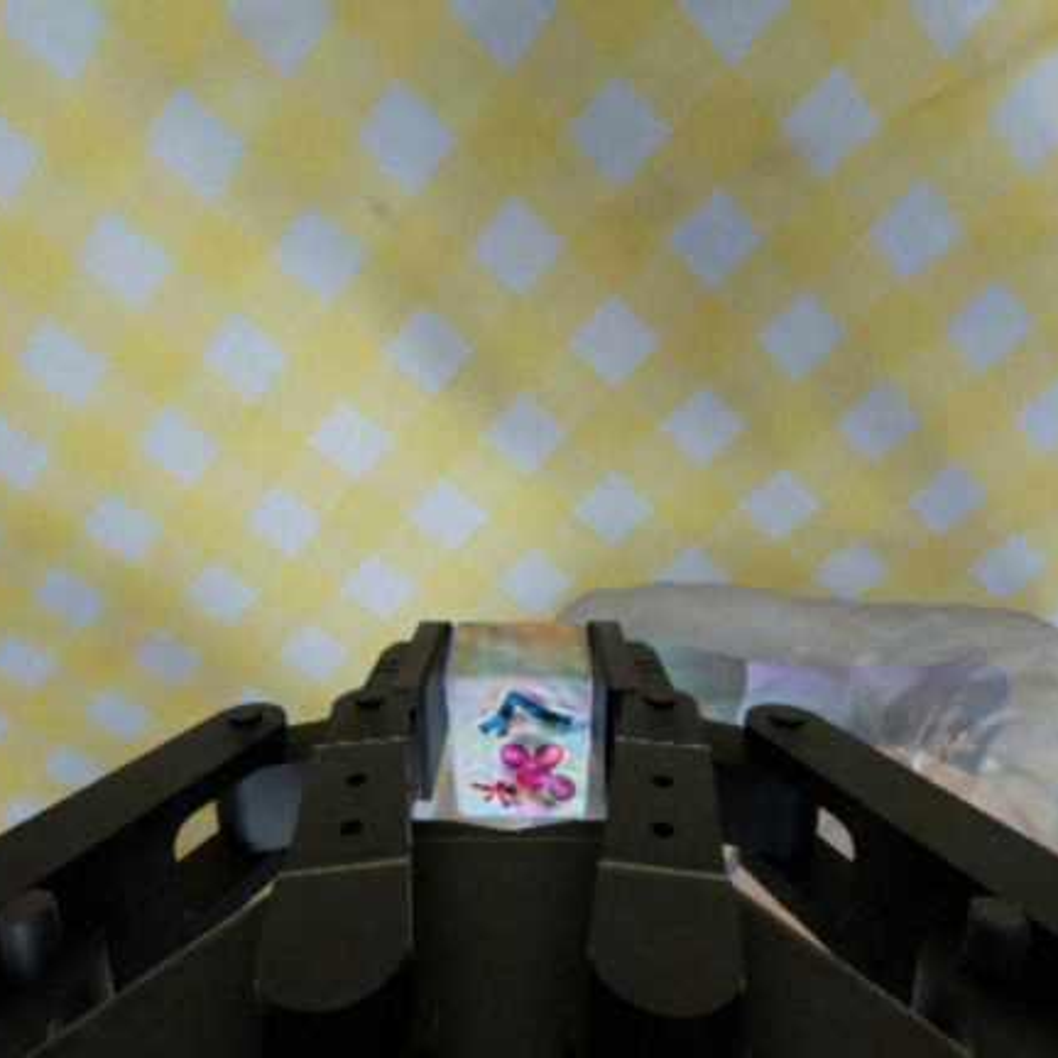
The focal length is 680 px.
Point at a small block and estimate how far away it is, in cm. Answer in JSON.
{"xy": [525, 686], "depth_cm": 14.0}
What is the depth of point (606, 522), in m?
0.322
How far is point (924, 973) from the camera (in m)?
0.070
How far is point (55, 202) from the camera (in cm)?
26.0
